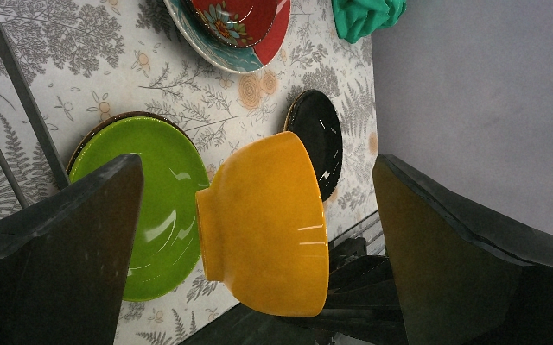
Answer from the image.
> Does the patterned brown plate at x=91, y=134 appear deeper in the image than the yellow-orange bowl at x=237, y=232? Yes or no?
Yes.
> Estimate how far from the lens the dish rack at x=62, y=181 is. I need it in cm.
23 cm, roughly.
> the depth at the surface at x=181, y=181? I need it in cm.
Approximately 43 cm.
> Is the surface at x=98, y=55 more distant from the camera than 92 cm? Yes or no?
No.
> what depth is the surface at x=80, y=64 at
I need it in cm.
It's 36 cm away.
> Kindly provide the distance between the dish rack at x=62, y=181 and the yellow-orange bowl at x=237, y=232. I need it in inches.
Estimated: 4 in.
